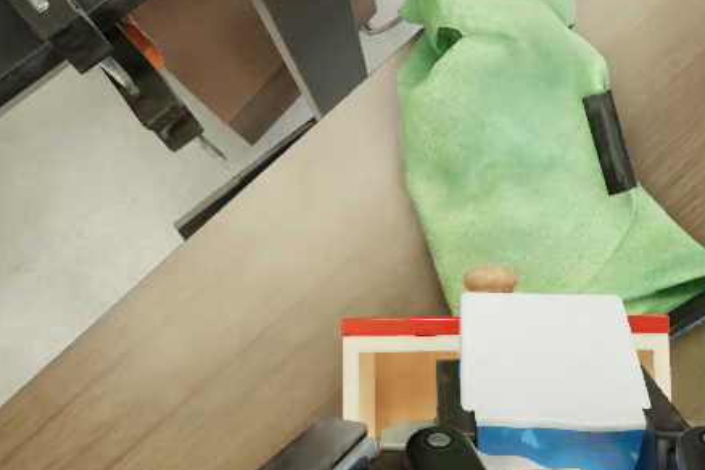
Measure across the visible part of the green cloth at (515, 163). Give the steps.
True size ≈ 10.7 cm
Endpoints: (418, 217), (616, 109)
Apparent size = √((616 − 418)² + (217 − 109)²) = 226 px
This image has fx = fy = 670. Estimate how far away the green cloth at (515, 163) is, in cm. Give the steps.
Distance = focal length × true size / apparent size = 670 × 10.7 / 226 = 31.7 cm
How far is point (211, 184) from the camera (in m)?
1.073
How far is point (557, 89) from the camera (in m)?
0.314
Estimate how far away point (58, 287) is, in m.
1.060
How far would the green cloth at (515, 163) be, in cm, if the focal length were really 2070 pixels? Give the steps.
Distance = focal length × true size / apparent size = 2070 × 10.7 / 226 = 98.0 cm
